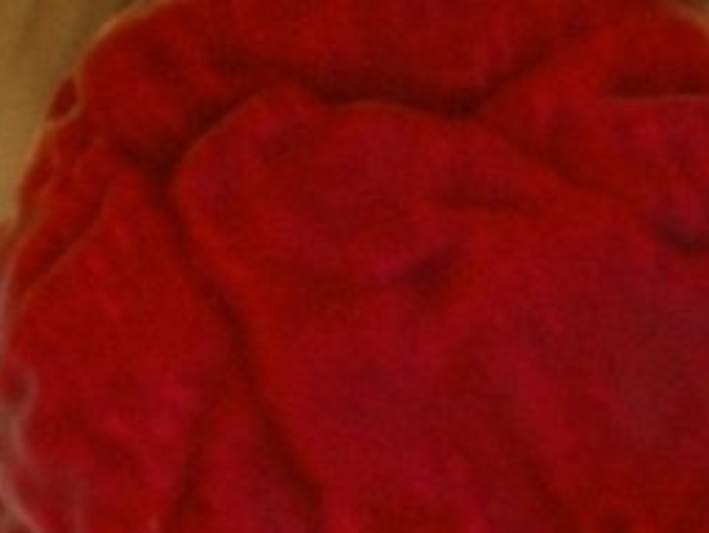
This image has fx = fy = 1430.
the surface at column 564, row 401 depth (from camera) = 7.2 cm
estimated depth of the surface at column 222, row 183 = 8.1 cm
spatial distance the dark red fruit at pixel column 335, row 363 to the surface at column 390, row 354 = 0.3 cm
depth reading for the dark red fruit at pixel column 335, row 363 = 7.5 cm
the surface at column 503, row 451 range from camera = 7.2 cm
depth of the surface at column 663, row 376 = 7.2 cm
